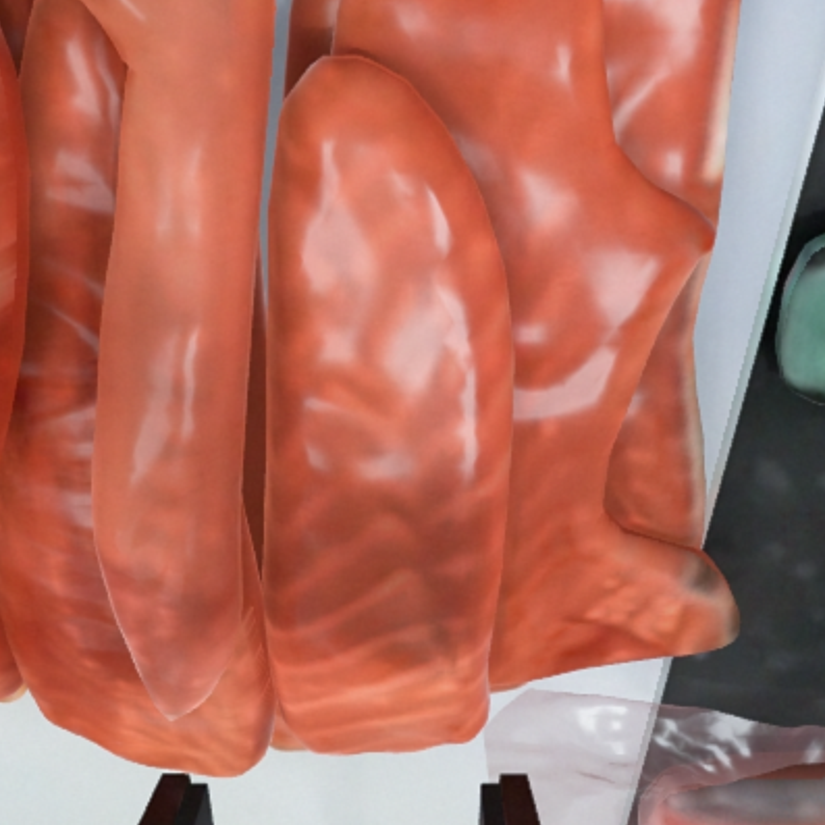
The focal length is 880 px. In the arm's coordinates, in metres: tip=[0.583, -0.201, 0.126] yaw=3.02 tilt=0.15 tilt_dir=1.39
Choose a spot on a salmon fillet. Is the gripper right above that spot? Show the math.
Salmon fillet: pixel (385, 343)
Going straight down, the gripper lands at: (361, 658)
Gap right in the picture ~ 0.006 m
Gap up in the picture ~ 0.062 m
Picture right, in the arm's axes = (cos(yaw), sin(yaw)) = (cos(3.02), sin(3.02)) = (-0.993, 0.121)
Picture up, in the arm's axes = (-sin(yaw), cos(yaw)) = (-0.121, -0.993)
Move = gap right * picture right + gap up * picture up = 0.006 * (-0.993, 0.121) + 0.062 * (-0.121, -0.993) = (-0.013, -0.061) m
Goal = tip + move = (0.583, -0.201) + (-0.013, -0.061) = (0.570, -0.262) m
Length of the move = sqrt((-0.013)**2 + (-0.061)**2) = 0.062 m
Lined up (within 0.02 m)? 0.062 >= 0.02, so no
